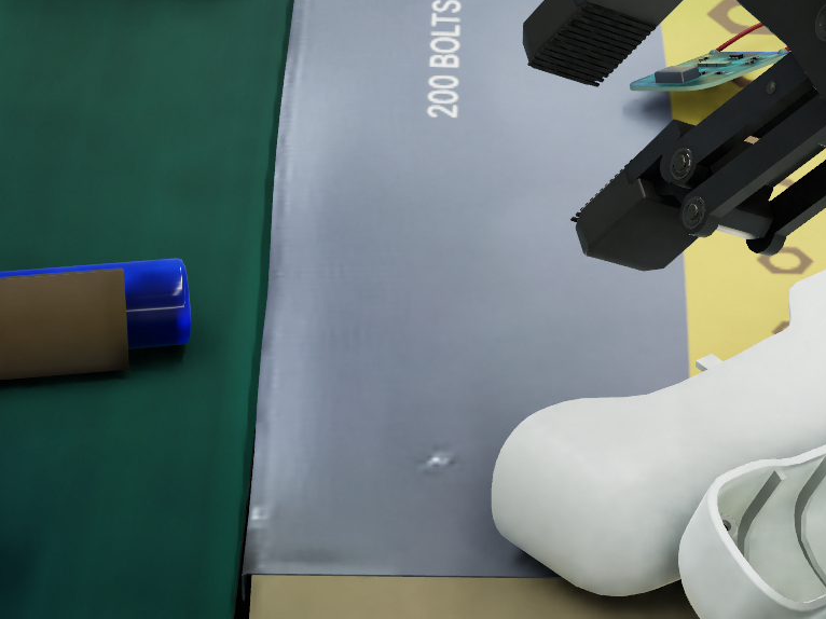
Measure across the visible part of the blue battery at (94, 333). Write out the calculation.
Actual size ≈ 2.2 cm
Edge pixels: (89, 265), (97, 371)
Size in the image = √((97 − 89)² + (371 − 265)²) = 106 px
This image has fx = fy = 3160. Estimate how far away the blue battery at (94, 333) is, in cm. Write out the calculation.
Distance = focal length × actual size / size in the image = 3160 × 2.2 / 106 = 65.6 cm
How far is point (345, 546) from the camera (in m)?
0.58
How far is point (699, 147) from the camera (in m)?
0.53
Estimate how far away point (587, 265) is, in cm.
66.8
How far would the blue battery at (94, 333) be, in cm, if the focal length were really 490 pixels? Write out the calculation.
Distance = focal length × actual size / size in the image = 490 × 2.2 / 106 = 10.2 cm
